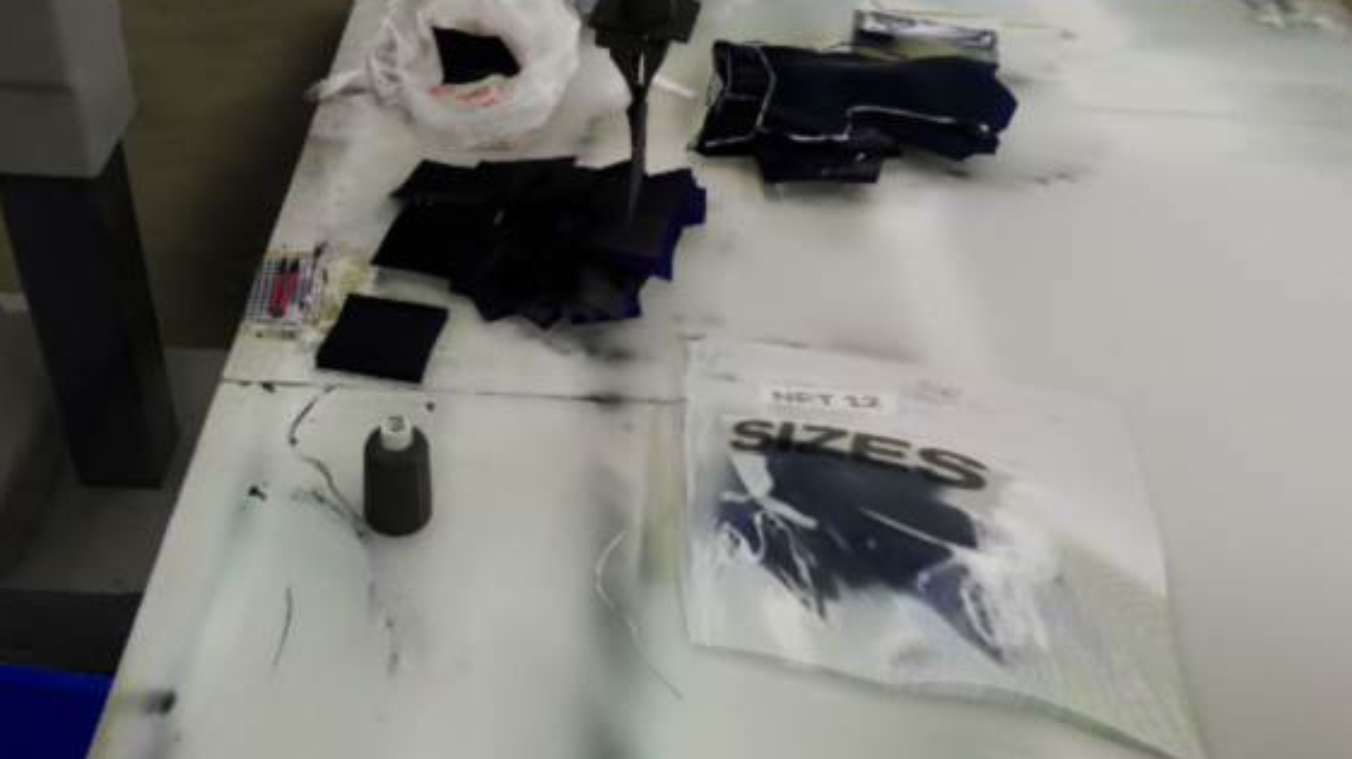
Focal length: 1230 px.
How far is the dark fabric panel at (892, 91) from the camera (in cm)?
169.3
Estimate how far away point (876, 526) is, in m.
1.085
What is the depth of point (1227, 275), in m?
1.486
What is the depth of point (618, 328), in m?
1.337
